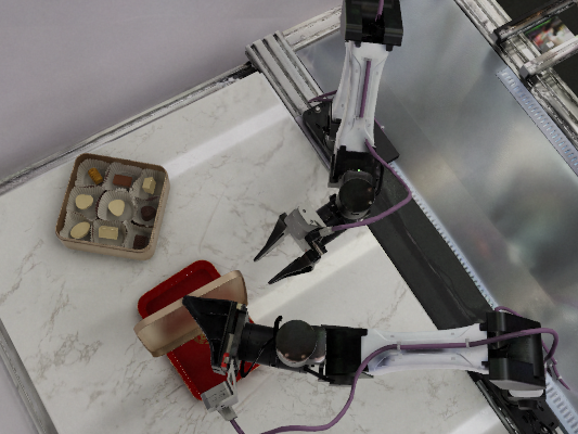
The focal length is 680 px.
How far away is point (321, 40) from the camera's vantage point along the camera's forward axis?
1567mm

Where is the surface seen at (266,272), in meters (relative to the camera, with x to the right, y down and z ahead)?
(-0.045, 0.112, 1.367)

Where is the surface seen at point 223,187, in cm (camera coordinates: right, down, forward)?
(-13.5, -6.2, 142.6)

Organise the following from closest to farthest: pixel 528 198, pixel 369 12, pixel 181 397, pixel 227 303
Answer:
pixel 227 303 < pixel 369 12 < pixel 181 397 < pixel 528 198

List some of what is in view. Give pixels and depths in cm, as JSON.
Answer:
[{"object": "beige box lid", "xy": [167, 326], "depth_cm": 112.2}, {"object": "white paper cup", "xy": [101, 164], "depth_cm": 140.6}]

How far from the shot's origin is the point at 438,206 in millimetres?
1439

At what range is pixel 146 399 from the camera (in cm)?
126.6

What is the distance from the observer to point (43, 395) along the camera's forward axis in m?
1.257

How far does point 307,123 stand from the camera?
1467 millimetres

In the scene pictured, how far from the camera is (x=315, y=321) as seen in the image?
4.390 feet

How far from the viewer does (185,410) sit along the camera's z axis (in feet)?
4.146

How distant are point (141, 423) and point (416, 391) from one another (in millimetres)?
519

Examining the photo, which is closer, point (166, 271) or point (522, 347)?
point (522, 347)

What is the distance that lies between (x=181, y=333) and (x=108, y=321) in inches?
7.70

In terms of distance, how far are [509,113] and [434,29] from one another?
0.267 meters

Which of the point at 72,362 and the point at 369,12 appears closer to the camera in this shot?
the point at 369,12

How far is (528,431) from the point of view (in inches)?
49.83

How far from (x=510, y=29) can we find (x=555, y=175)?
36.6 cm
